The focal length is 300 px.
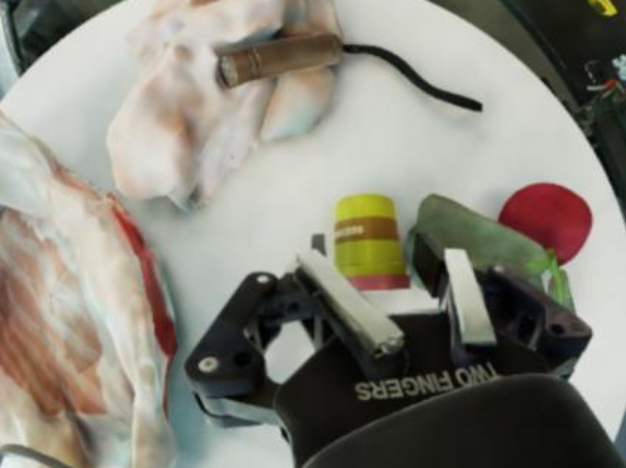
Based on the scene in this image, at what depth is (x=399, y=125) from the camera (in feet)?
0.699

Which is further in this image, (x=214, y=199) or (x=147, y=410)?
(x=214, y=199)

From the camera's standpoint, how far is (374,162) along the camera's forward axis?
0.210m

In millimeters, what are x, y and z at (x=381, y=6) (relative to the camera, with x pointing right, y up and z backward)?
(63, 215, -224)

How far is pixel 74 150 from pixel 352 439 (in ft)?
0.978

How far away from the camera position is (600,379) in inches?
7.74

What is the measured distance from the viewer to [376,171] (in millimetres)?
209

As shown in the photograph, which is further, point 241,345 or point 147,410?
point 147,410

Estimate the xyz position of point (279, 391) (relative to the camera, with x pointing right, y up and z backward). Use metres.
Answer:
(-0.009, -0.041, -0.071)

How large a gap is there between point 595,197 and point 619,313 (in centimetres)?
13.5

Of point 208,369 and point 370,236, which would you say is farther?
point 370,236

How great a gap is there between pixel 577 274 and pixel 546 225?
0.125 m

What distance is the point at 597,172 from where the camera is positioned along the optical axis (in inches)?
8.49

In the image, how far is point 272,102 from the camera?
0.193 metres

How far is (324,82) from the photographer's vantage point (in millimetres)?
197

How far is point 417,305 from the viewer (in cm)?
20.2

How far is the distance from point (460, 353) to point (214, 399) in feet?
0.228
